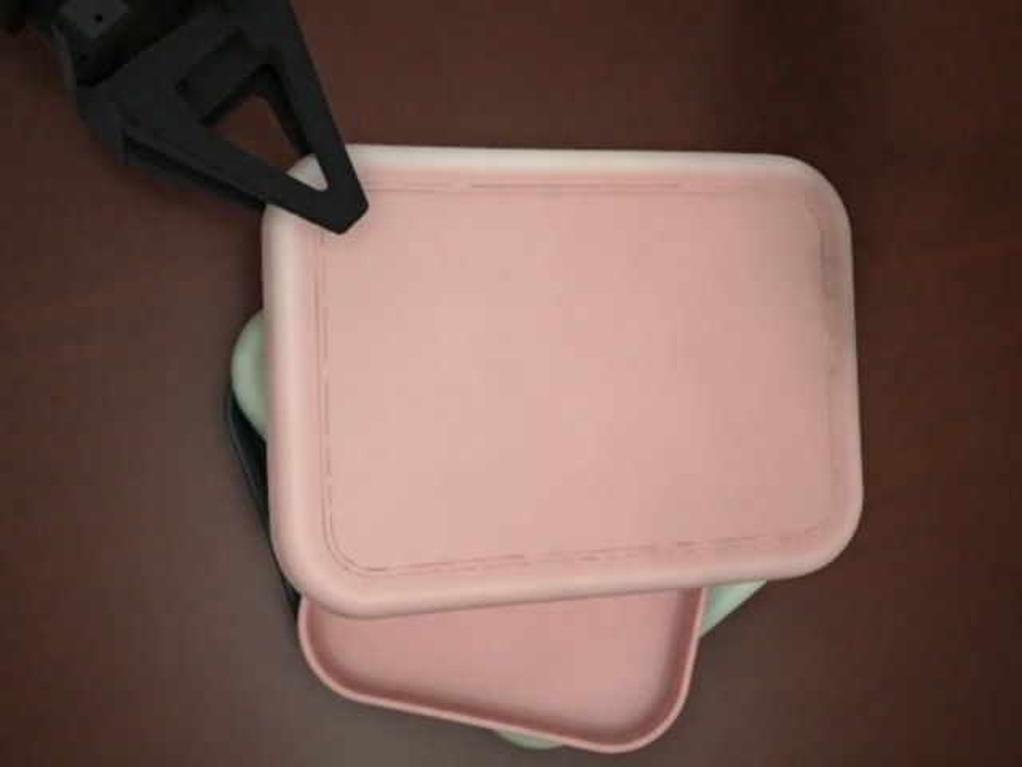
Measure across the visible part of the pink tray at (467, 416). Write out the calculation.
Physical span ~ 16.4 cm
Edge pixels: (551, 150), (570, 600)
Span in pixels = sqrt((570 - 551)**2 + (600 - 150)**2) = 450 px
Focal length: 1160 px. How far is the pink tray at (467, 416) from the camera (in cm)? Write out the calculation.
Distance = focal length * physical span / span in pixels = 1160 * 16.4 / 450 = 42.3 cm
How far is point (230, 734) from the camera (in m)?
0.515
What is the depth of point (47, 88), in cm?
53.0
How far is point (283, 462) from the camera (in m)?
0.393
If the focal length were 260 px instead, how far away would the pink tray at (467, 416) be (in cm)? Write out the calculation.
Distance = focal length * physical span / span in pixels = 260 * 16.4 / 450 = 9.5 cm
